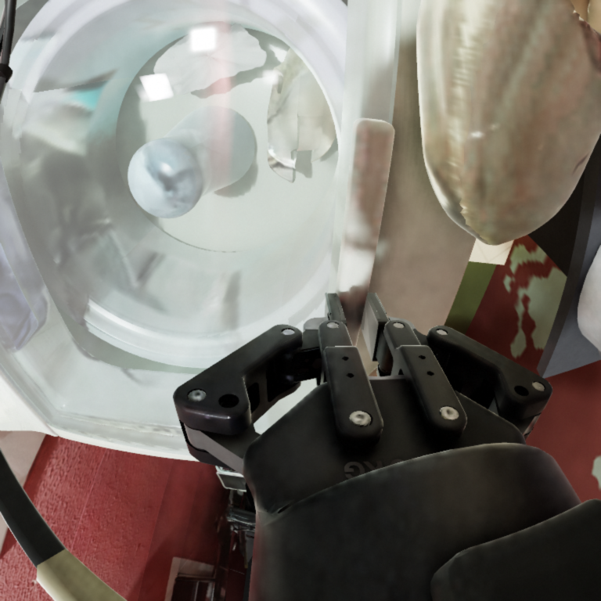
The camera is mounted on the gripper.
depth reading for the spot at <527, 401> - 8.0 cm
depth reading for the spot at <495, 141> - 8.6 cm
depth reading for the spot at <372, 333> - 14.7 cm
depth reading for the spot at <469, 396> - 11.0 cm
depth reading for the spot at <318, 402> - 8.8 cm
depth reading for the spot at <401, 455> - 6.9 cm
